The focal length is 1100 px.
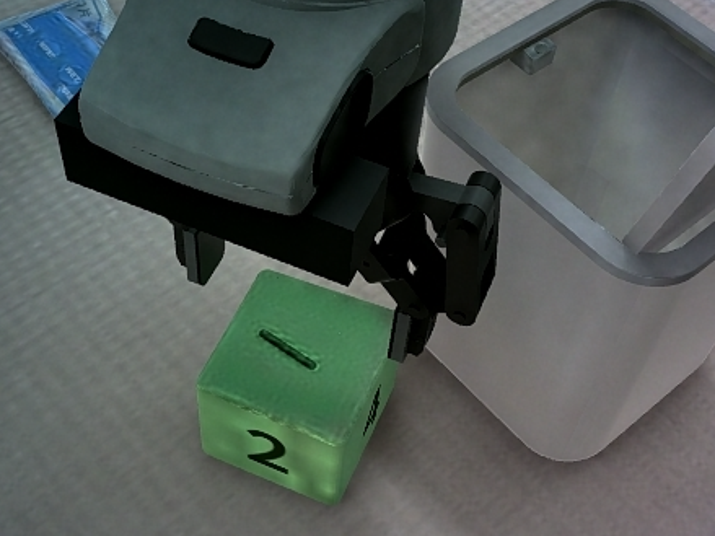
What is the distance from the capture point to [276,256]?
31.3 centimetres

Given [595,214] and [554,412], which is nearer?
[554,412]

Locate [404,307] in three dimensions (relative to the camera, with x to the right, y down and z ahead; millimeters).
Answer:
(18, 15, 421)

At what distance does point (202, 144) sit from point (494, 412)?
1.021 feet

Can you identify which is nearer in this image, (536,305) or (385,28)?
(385,28)

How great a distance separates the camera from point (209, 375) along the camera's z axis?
485 mm

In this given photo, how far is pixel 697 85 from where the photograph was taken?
515mm

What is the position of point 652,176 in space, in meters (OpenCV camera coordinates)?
(0.154, -0.048, 0.569)

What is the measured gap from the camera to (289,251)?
0.308 m

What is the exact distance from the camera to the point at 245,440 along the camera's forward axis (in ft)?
1.651

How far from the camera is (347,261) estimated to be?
30.1cm

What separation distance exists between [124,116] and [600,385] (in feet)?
0.883

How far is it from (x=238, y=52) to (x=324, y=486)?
0.272 m

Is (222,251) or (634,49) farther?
(634,49)

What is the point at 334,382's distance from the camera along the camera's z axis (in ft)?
1.599

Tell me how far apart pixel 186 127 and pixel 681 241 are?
368mm

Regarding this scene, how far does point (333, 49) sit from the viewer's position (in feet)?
0.929
